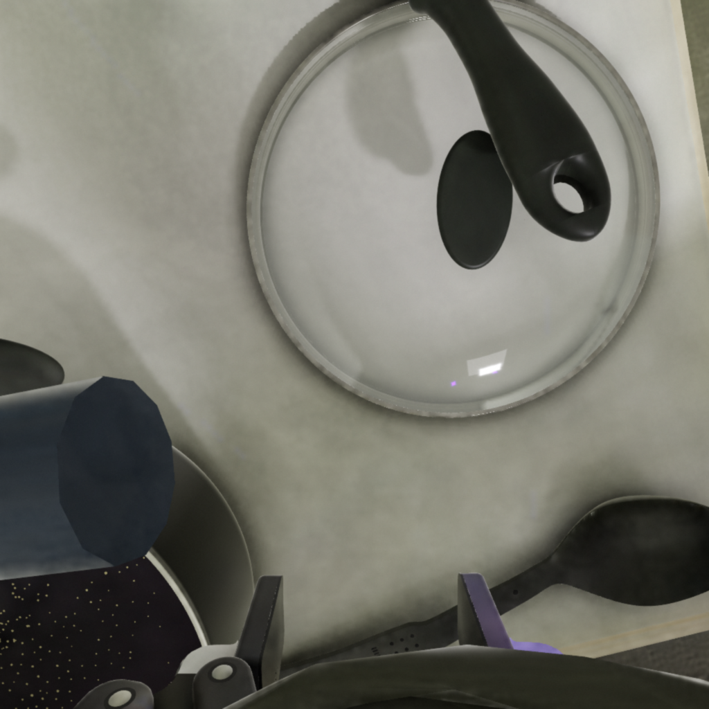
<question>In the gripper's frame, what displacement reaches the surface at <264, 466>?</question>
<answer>0.061 m to the left; 0.017 m down; 0.167 m forward</answer>
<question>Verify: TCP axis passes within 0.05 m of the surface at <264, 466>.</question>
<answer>no</answer>
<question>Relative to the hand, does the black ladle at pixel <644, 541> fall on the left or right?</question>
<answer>right</answer>
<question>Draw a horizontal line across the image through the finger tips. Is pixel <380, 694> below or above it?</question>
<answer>below</answer>
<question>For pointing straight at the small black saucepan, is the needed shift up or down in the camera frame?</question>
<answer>up</answer>
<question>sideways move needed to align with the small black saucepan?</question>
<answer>0.067 m to the right</answer>
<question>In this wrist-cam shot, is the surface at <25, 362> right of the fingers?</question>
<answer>no</answer>
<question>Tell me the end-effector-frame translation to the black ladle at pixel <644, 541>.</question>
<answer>0.175 m to the right; 0.065 m down; 0.163 m forward</answer>
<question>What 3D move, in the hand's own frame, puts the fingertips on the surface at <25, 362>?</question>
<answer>0.135 m to the left; 0.064 m up; 0.058 m forward</answer>
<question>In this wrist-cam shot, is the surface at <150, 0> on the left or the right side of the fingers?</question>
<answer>left</answer>
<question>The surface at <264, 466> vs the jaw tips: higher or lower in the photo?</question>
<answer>higher</answer>
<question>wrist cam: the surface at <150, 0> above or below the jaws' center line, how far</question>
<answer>0.250 m up</answer>
